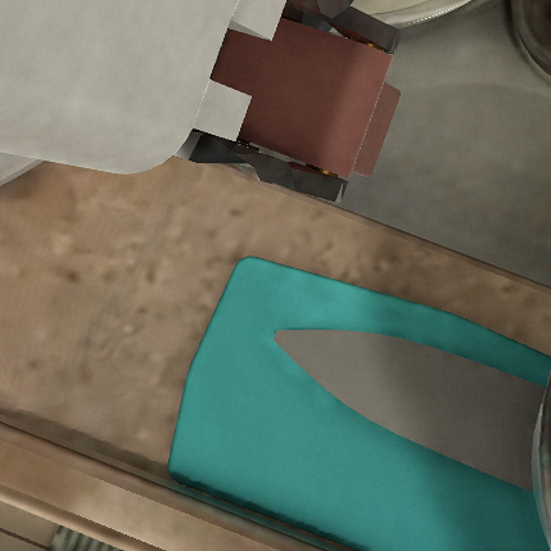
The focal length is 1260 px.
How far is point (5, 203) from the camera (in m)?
0.43
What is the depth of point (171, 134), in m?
0.16
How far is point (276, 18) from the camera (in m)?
0.18
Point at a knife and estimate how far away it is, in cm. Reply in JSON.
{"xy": [452, 391], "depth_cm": 42.2}
